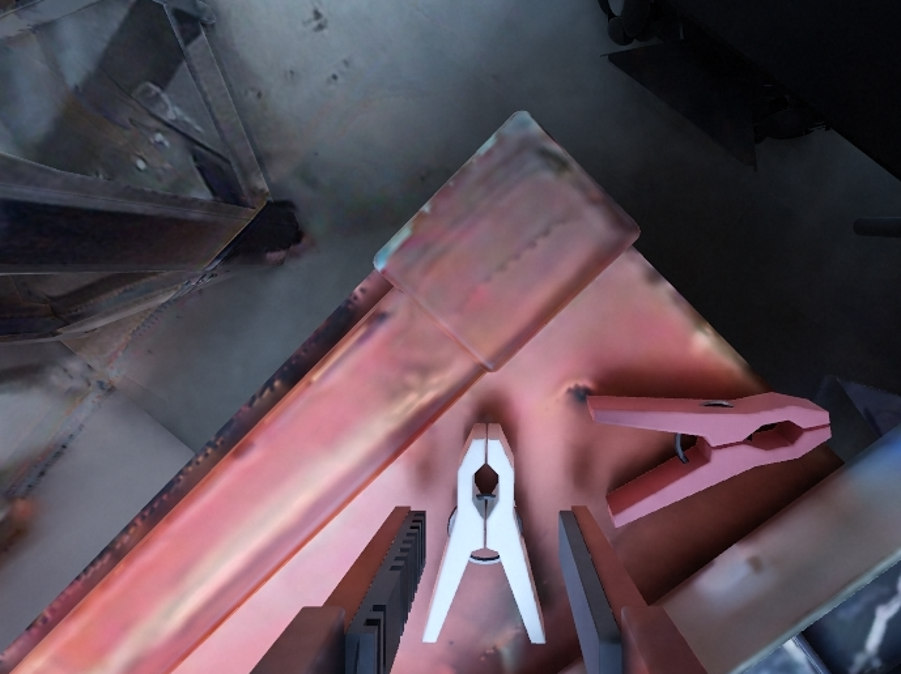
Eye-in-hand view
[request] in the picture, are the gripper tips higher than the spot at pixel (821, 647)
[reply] Yes.
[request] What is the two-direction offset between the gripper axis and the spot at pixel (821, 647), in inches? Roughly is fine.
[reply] Needs 3 inches right and 1 inch down to point at the spot at pixel (821, 647).
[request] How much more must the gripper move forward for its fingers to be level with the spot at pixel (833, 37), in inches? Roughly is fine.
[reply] 10 inches along the approach axis.
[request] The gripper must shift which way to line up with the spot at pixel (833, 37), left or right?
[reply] Right!
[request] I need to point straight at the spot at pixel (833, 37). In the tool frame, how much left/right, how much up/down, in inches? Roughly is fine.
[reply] To center the spot at pixel (833, 37) on the tool axis, the gripper moves 9 inches right and 10 inches up.
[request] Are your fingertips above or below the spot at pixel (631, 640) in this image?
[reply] In the image, the fingertips are above the spot at pixel (631, 640).
